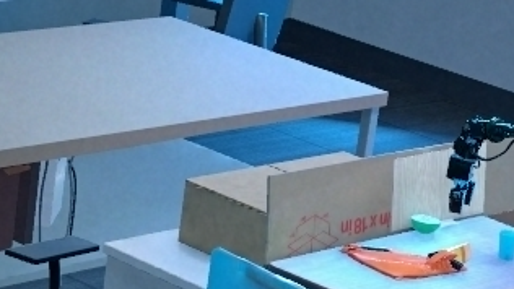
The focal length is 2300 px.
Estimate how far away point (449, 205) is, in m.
4.579
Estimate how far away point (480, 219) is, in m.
4.782
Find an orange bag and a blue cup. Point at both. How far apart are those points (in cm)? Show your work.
Orange bag: pixel (396, 260), depth: about 441.4 cm
Blue cup: pixel (506, 245), depth: about 452.5 cm
Gap in the image plane: about 22.6 cm
Depth gap = 452.5 - 441.4 = 11.1 cm
Straight-line distance = sqrt(gap in the image plane^2 + depth gap^2) = sqrt(22.6^2 + 11.1^2) = 25.2 cm
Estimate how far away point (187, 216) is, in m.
4.701
